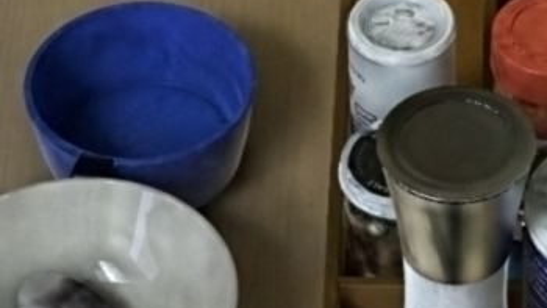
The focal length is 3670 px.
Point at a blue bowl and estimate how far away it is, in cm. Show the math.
Pixel: (130, 121)
Edges: (26, 72), (249, 120)
Size in the image = sqrt((249 - 26)^2 + (120 - 72)^2) = 228 px
Physical size: about 11.0 cm
Distance from the camera = focal length * physical size / size in the image = 3670 * 11.0 / 228 = 177.1 cm
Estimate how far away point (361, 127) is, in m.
1.691
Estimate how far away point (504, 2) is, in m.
1.830
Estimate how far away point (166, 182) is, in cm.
170.6
